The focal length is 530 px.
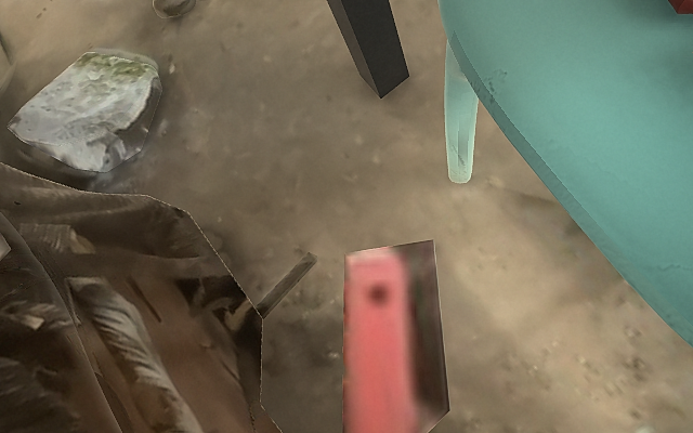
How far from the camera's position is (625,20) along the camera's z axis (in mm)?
199

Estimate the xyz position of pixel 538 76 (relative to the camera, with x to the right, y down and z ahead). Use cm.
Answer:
(7.4, -5.4, 20.2)

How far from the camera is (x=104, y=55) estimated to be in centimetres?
76.1

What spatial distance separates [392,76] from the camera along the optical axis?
62.1cm

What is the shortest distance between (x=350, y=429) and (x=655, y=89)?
16.7 centimetres

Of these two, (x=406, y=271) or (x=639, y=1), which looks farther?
(x=639, y=1)

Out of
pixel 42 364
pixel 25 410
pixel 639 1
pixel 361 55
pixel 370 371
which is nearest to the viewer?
pixel 370 371

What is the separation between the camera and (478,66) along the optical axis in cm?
21.9

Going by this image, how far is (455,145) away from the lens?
0.46 m

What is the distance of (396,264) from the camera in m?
0.10

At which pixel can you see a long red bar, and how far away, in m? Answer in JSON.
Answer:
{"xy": [397, 396], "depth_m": 0.093}

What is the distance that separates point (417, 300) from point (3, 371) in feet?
0.94

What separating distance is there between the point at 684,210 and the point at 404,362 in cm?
13.2

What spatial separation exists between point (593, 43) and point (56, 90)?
2.330ft

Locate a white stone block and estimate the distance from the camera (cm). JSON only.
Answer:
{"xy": [96, 116], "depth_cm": 68.0}

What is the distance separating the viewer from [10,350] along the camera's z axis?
0.30 m

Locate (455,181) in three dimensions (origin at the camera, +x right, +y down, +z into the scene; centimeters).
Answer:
(12.1, -3.9, 58.8)

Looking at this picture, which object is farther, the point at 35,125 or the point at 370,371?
the point at 35,125

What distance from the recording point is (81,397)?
316 millimetres
